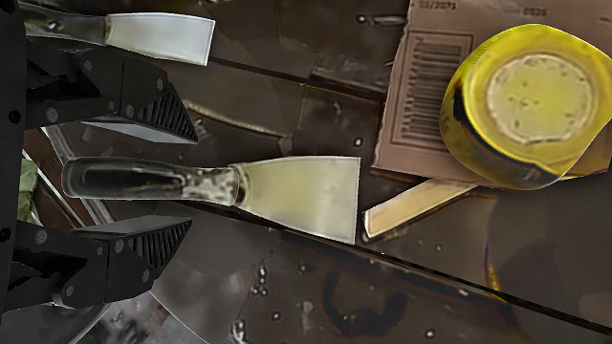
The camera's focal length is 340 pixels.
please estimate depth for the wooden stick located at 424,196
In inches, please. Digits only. 8.4
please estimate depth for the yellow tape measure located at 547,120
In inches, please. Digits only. 6.7
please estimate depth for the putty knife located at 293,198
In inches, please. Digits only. 8.5
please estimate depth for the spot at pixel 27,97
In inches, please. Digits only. 4.0
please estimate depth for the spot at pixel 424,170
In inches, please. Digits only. 8.3
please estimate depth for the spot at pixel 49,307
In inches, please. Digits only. 15.3
